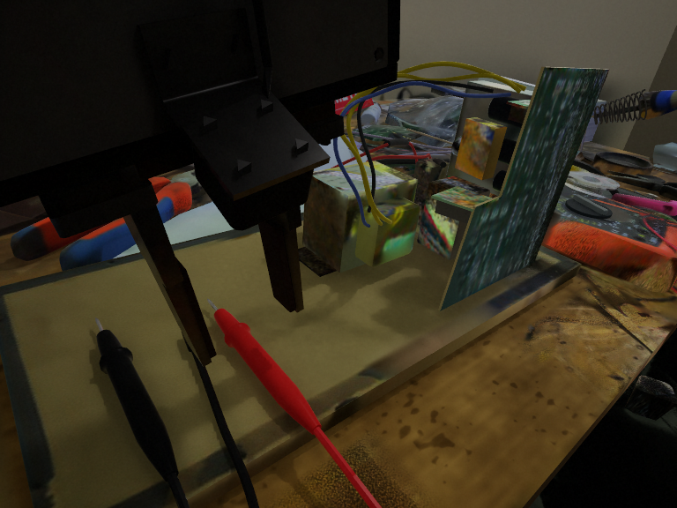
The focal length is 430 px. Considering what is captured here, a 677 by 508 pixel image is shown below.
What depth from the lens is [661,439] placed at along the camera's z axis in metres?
0.554

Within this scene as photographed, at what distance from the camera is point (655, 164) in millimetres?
651

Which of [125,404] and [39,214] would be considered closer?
[125,404]

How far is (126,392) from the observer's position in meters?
0.183

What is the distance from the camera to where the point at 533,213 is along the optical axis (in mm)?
293

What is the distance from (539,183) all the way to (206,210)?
0.266m

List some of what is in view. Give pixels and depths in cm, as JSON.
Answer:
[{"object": "red multimeter probe", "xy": [239, 340], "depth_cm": 21.8}, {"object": "black multimeter probe", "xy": [139, 416], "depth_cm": 17.3}]

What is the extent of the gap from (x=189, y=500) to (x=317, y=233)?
0.184m

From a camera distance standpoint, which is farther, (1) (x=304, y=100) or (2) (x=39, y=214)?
(2) (x=39, y=214)

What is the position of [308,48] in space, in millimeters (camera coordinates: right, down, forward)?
(-9, -61, 128)

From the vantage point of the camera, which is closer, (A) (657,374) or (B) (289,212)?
(B) (289,212)

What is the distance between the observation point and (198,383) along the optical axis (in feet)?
0.671

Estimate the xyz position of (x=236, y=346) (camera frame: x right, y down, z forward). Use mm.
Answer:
(-51, 46, 218)

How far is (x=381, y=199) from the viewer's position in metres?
0.290

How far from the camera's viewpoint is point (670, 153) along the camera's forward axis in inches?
26.92

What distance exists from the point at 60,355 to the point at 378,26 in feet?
0.673

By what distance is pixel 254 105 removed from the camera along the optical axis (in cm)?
11.3

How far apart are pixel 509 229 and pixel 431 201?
0.064 metres
